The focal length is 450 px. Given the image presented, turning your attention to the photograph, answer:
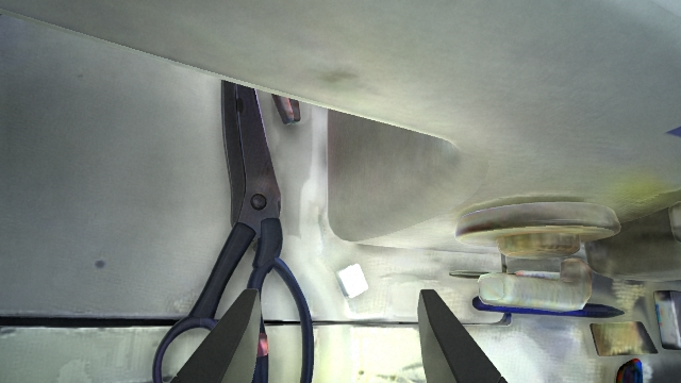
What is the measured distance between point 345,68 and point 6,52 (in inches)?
8.09

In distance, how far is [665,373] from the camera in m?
0.387

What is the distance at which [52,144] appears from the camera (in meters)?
0.219

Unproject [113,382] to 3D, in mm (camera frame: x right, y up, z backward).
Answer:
(-104, -87, -207)

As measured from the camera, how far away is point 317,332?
25.7cm

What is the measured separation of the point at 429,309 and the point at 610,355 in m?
0.316

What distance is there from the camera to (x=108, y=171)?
0.228 meters

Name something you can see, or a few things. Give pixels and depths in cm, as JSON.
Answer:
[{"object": "small white block", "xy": [354, 278], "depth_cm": 26.6}, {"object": "beige rectangular block", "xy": [634, 335], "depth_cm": 37.7}, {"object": "white sewing machine lever", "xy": [555, 296], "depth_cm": 23.8}]

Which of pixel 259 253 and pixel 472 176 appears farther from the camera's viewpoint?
pixel 259 253

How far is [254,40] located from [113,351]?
0.593 feet

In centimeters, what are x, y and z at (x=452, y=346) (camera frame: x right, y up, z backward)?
(2.7, -3.8, -11.0)

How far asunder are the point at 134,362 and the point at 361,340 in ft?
0.401

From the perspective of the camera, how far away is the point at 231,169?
25.2cm

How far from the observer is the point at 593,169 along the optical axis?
171mm

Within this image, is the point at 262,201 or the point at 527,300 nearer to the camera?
the point at 527,300

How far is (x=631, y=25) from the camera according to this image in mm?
93

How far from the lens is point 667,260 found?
227 mm
